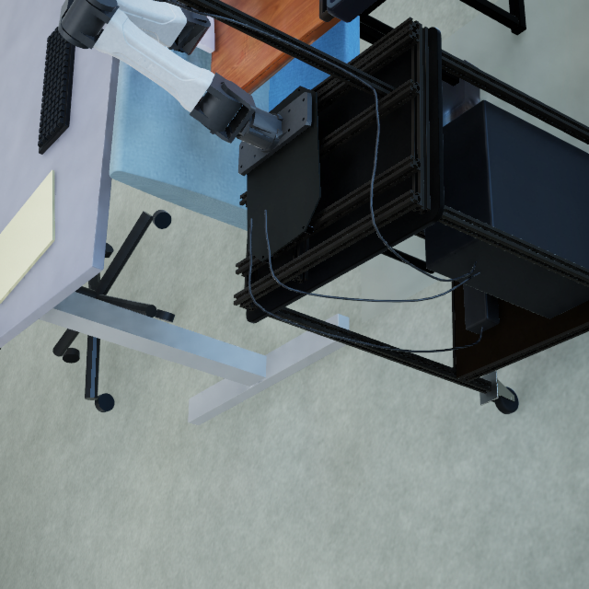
For my depth test, please say which of the computer keyboard at (52,108) and the spot at (454,240) is the farther object.
=> the computer keyboard at (52,108)
What's the distance between the spot at (416,25) and the computer keyboard at (52,108)?
=> 1.26 metres
Estimate the camera's range to the spot at (287,178).
=> 2.26 metres
Let me know the depth of the spot at (5,214).
=> 3.25 metres
